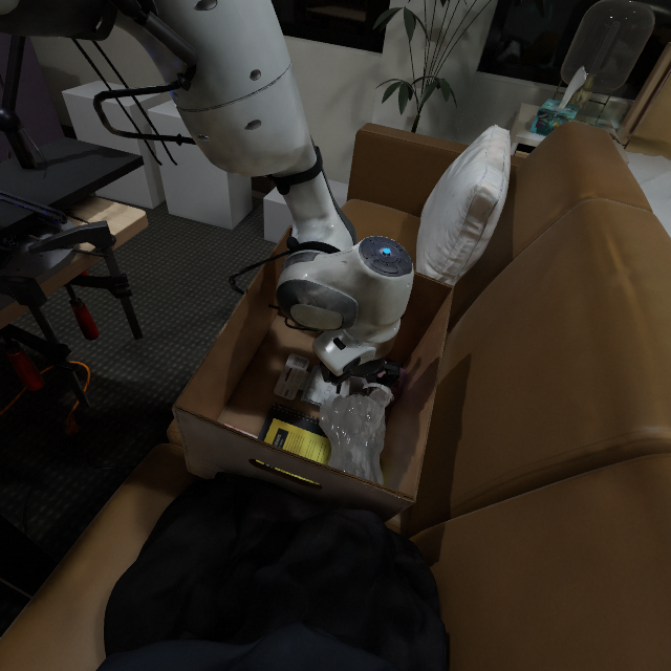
Prompt: the depth at the white pillow @ <484, 178>?
Response: Approx. 871 millimeters.

Prompt: For this image, determine the depth of the lamp @ <621, 38>.
Response: Approx. 1354 millimeters.

Prompt: I need the actual distance from the spot at pixel <657, 599> to the white pillow @ <484, 178>, not the on-screen one.
Response: Approx. 793 millimeters.

Prompt: What's the camera depth reading for the spot at pixel <171, 112>?
Response: Approx. 1817 millimeters.

Prompt: How far does the camera sit from the spot at pixel <561, 25>?
Response: Approx. 1649 millimeters.

Prompt: farther from camera: the potted plant @ <405, 87> or the spot at pixel <175, 26>?
Response: The potted plant @ <405, 87>.

Prompt: Of the spot at pixel <490, 537> and the spot at pixel <41, 384>, which lies nearer to the camera?
Response: The spot at pixel <490, 537>.

Prompt: How far is the spot at pixel <657, 599> from where the picture was taken?
Response: Approx. 303 millimeters.

